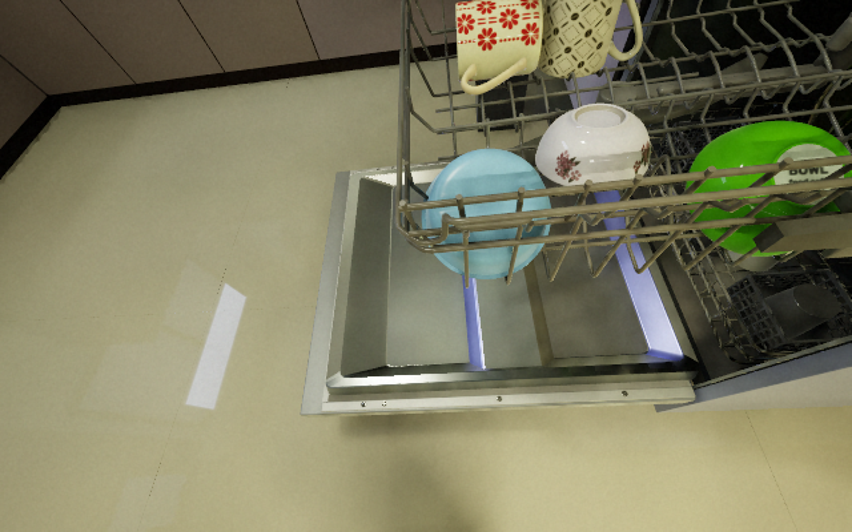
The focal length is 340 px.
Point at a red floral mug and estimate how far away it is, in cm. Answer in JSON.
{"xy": [485, 55], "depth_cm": 38.4}
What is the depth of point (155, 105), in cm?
144.6
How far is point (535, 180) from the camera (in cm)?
25.4
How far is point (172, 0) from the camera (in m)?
1.148
